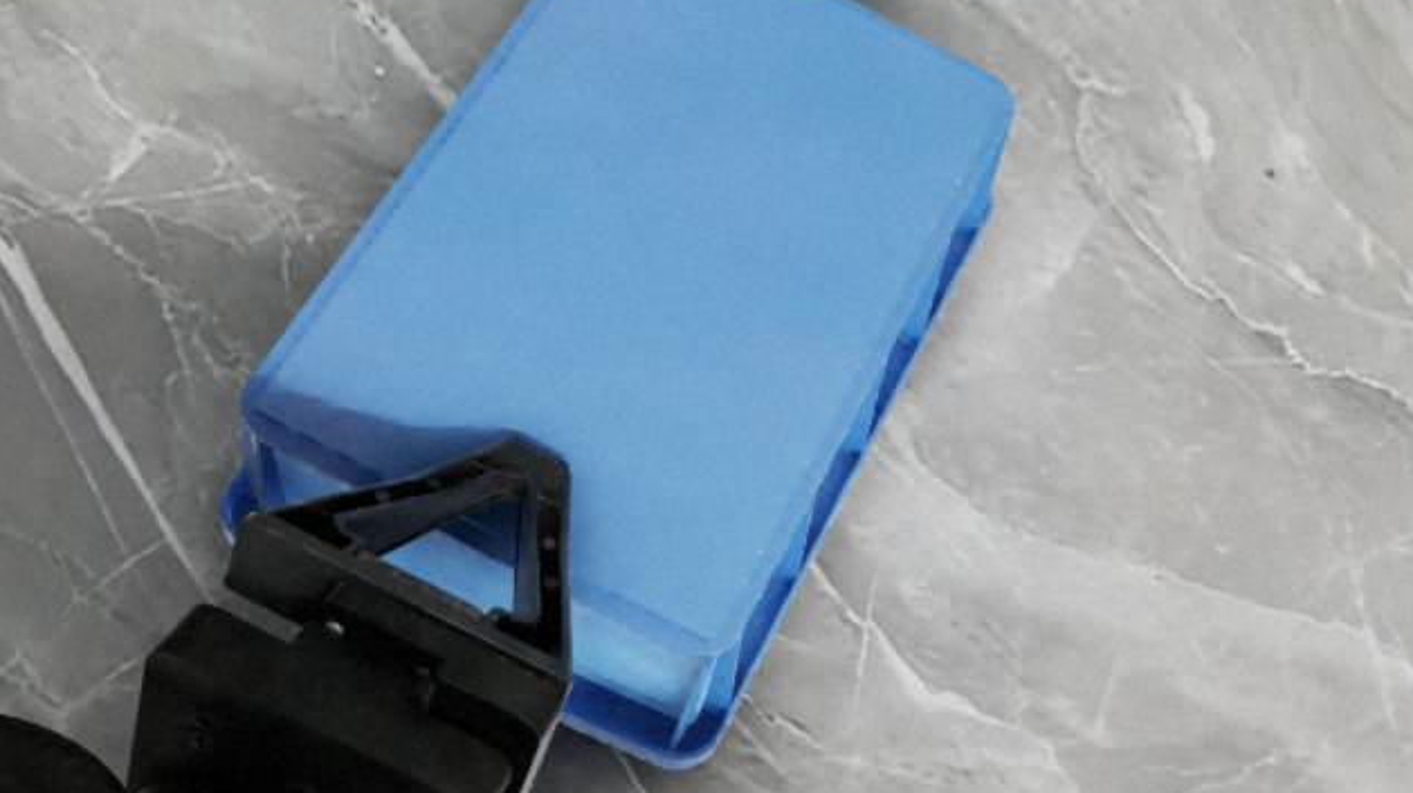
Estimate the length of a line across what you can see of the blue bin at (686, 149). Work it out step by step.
Real span ≈ 13.7 cm
Edge pixels: (386, 194), (871, 446)
Apparent span = √((871 - 386)² + (446 - 194)²) = 547 px
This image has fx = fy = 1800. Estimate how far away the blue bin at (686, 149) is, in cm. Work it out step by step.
Depth = focal length · real span / apparent span = 1800 · 13.7 / 547 = 45.1 cm
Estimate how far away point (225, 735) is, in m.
0.318
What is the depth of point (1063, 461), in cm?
51.0
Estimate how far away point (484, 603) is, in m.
0.424
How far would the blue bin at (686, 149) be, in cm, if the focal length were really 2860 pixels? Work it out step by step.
Depth = focal length · real span / apparent span = 2860 · 13.7 / 547 = 71.6 cm
